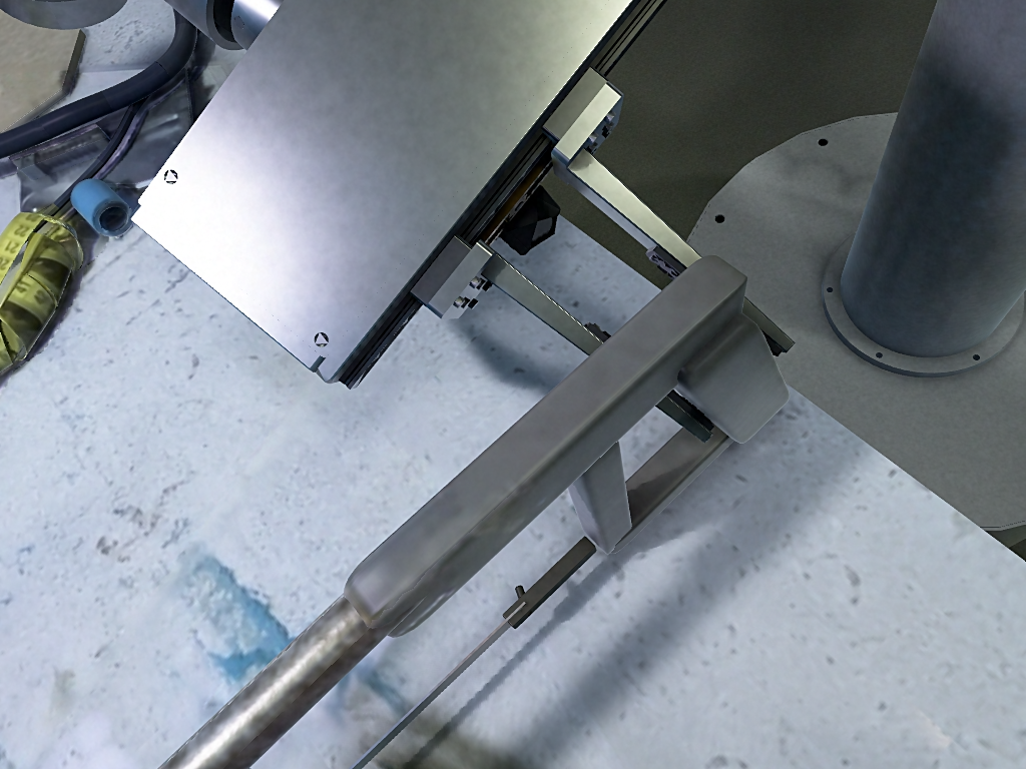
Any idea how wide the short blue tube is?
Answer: 21mm
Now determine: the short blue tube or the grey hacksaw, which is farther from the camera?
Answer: The short blue tube
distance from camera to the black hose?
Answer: 431mm
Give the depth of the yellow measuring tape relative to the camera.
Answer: 398mm
